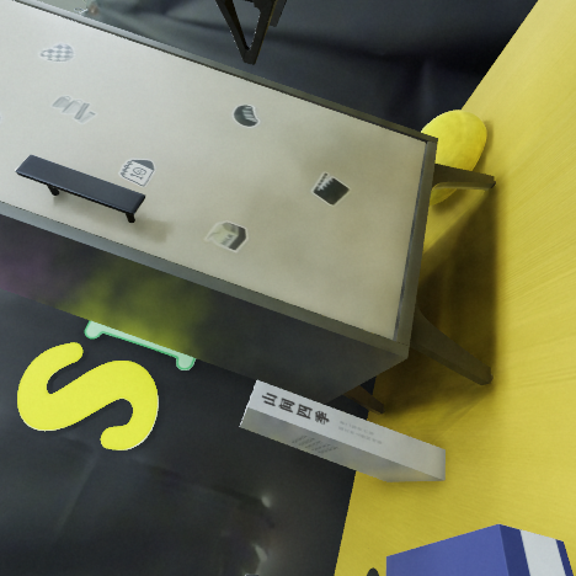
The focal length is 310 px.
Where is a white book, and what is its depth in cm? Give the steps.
Location: (316, 427)
Endpoints: (248, 403), (445, 476)
Size in pixels = √((445 - 248)² + (476 - 403)²) = 210 px
Physical size ≈ 26.0 cm
Distance = focal length × physical size / size in pixels = 310 × 26.0 / 210 = 38.4 cm
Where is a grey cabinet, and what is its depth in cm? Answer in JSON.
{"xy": [187, 260], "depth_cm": 35.7}
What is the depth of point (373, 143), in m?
0.48
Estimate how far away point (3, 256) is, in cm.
46.3
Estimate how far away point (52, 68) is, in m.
0.45
